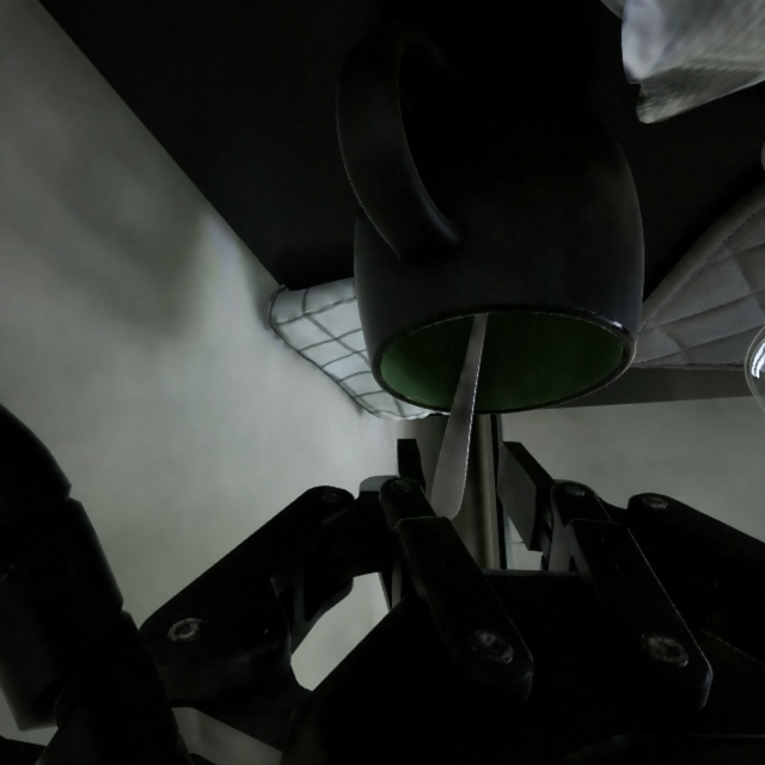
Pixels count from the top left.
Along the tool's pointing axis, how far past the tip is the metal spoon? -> The metal spoon: 2.6 centimetres.
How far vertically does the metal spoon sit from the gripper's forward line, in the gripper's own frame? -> Around 0.7 centimetres up, I think.
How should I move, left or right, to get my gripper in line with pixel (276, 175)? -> That's left.
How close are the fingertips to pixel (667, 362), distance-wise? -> It's 28.8 centimetres.
